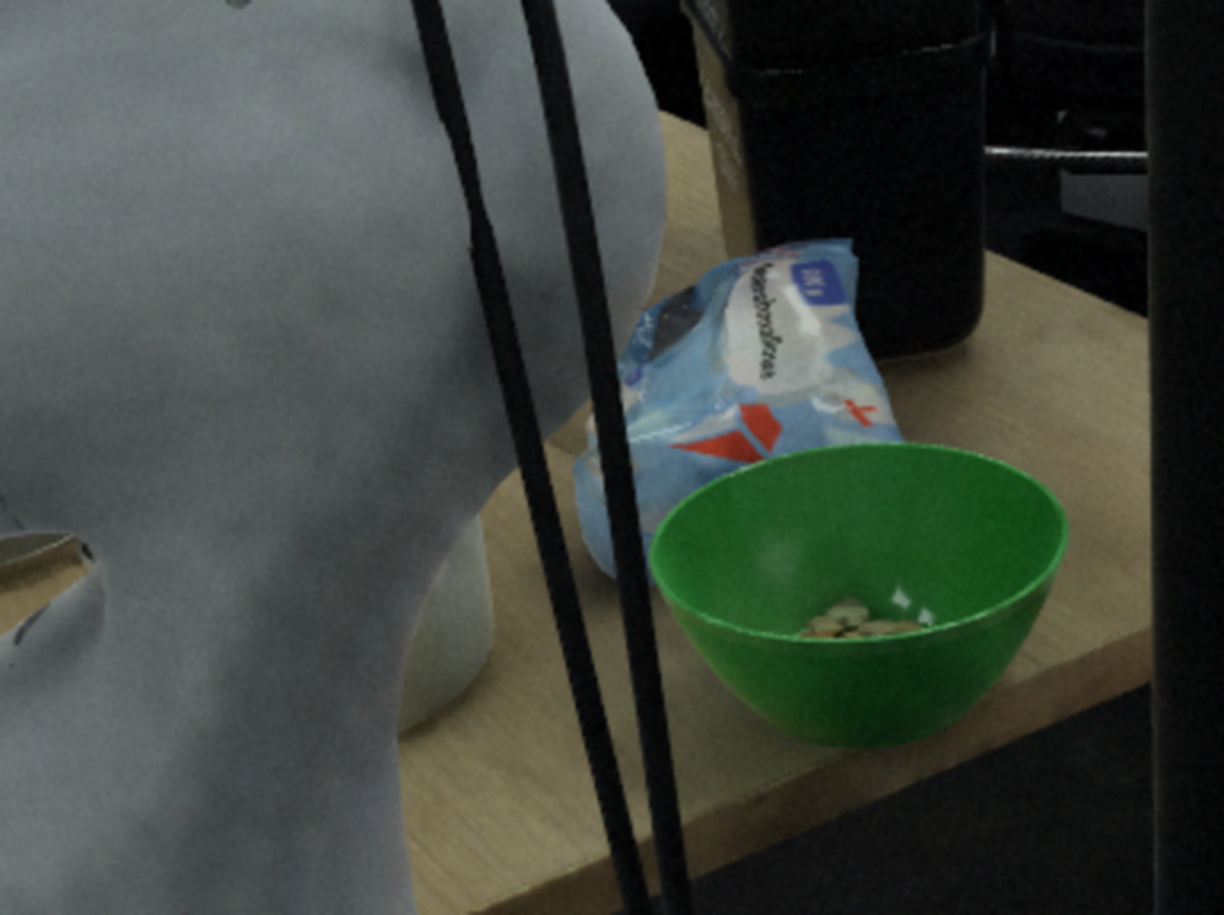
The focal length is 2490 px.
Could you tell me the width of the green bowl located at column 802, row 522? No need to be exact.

approximately 5 in

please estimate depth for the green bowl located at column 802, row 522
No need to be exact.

approximately 40 in

